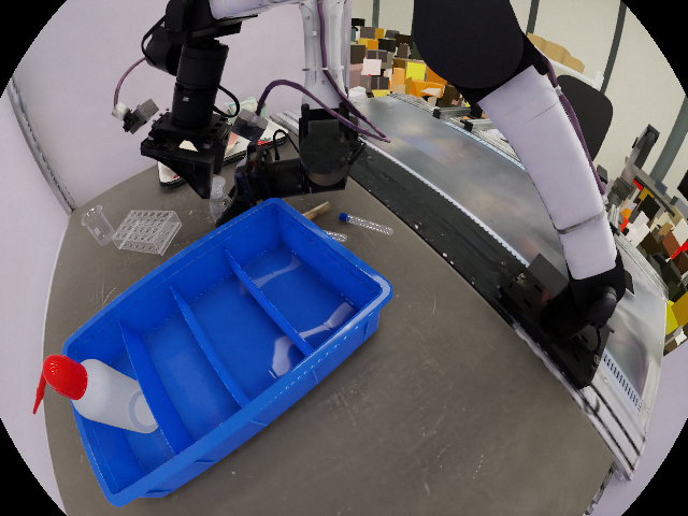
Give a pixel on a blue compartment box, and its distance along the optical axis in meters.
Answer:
(280, 274), 0.339 meters

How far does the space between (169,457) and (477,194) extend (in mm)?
658

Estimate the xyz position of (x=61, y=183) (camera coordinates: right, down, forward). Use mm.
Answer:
(-834, -221, 420)

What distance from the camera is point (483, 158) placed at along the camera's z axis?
1.959ft

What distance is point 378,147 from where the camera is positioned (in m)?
0.590

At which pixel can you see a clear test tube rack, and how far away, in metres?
(167, 233), 0.373 metres

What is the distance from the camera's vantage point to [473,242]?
39.1 cm

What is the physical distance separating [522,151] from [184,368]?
0.392 m

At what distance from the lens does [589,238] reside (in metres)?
0.154

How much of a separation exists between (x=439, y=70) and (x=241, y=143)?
24.03 inches

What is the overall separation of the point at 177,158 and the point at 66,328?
0.374 m

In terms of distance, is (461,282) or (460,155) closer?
(461,282)

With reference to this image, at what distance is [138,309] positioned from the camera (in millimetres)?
238

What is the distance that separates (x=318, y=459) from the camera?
20.5 cm

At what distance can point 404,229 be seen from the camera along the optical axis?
1.351ft

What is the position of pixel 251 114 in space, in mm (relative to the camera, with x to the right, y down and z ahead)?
(-125, -193, 300)

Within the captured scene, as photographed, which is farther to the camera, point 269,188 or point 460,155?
point 460,155

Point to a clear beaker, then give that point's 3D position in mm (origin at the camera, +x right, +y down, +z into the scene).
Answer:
(103, 229), at (-477, -57, 361)

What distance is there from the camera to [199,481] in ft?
0.567

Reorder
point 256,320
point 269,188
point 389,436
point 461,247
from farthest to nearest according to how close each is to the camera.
point 461,247, point 269,188, point 256,320, point 389,436
